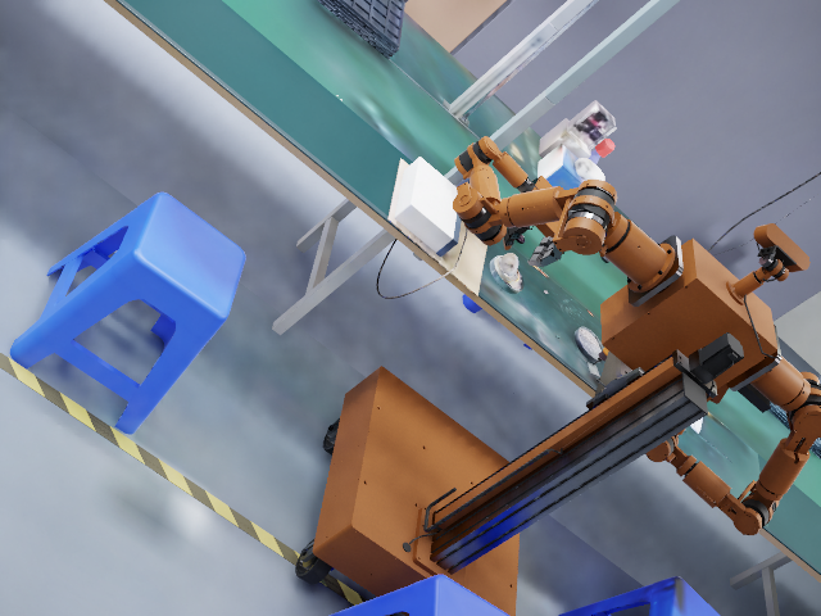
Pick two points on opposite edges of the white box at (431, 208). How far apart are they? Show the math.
True size ≈ 20.9 cm
Edges: (401, 182), (459, 232)
Size in the image = √((459 - 401)² + (232 - 182)²) = 77 px
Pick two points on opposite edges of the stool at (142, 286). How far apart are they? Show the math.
True size ≈ 48.1 cm
Edges: (80, 370), (197, 215)
Size in the image = √((197 - 80)² + (370 - 215)²) = 194 px
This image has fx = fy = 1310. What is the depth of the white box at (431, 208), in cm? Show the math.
Distance from the camera = focal length × true size / size in the image = 1310 × 20.9 / 77 = 355.6 cm
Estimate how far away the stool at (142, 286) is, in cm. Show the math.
Distance from the camera = focal length × true size / size in the image = 1310 × 48.1 / 194 = 324.8 cm
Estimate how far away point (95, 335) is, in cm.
349.2
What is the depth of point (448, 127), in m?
3.932
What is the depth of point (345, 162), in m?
3.394
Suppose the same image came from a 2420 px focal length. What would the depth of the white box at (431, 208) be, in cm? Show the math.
Distance from the camera = focal length × true size / size in the image = 2420 × 20.9 / 77 = 656.9 cm
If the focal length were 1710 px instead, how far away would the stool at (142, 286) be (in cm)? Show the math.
Distance from the camera = focal length × true size / size in the image = 1710 × 48.1 / 194 = 424.0 cm
